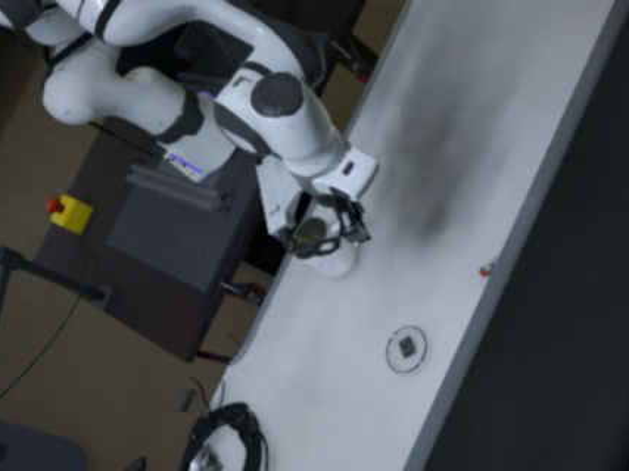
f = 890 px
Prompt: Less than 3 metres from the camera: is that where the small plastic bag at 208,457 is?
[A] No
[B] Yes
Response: [B] Yes

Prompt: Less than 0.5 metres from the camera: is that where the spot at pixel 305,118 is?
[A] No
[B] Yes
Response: [A] No

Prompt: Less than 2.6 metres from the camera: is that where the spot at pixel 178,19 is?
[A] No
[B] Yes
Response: [B] Yes

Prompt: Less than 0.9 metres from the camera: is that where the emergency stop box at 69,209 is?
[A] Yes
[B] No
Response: [B] No

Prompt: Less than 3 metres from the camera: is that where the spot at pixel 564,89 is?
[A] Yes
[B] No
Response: [A] Yes

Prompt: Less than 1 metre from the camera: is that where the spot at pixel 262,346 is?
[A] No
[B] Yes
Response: [A] No

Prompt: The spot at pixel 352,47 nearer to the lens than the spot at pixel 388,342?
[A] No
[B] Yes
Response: [A] No

